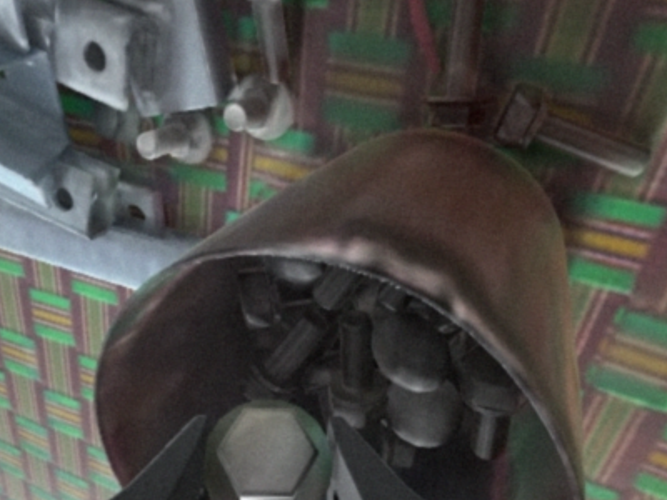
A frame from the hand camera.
Distance of the grey hex bolt at (254, 472) from the lens, in inches? Just the number.
3.5
Find how much deeper the loose bolt at (195, 145) is than the spot at pixel (512, 170) in this image. Give it in inches. Just the number.
1.9
Please compare the spot at pixel (274, 45) and the spot at pixel (412, 312) and say which is nearer to the camera.
spot at pixel (412, 312)
How far off is the spot at pixel (432, 182) from whoever took this picture, in inches? Just the number.
5.6
Which of these is closer to the viewer: the spot at pixel (49, 140) or the spot at pixel (285, 420)?
spot at pixel (285, 420)
Using depth, how far is the grey hex bolt at (254, 472) from the loose bolt at (195, 145), in inches? Just the number.
6.9
